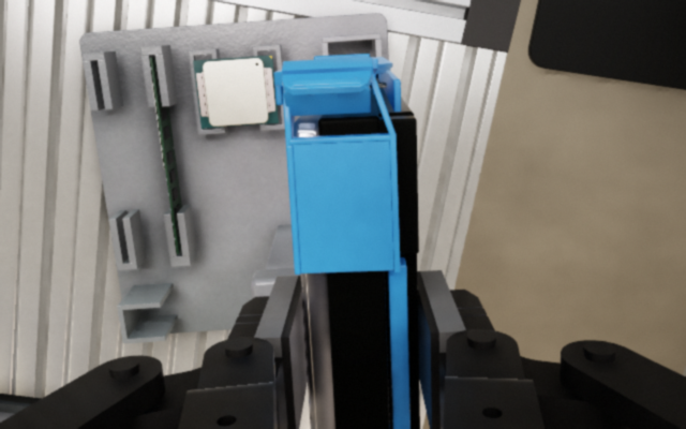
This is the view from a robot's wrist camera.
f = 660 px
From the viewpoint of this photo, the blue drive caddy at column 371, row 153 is 0.124 metres away.
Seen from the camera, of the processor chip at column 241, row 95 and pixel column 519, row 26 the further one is pixel column 519, row 26.
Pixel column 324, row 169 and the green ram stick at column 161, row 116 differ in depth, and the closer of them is pixel column 324, row 169.
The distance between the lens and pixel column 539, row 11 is 1.220 metres.
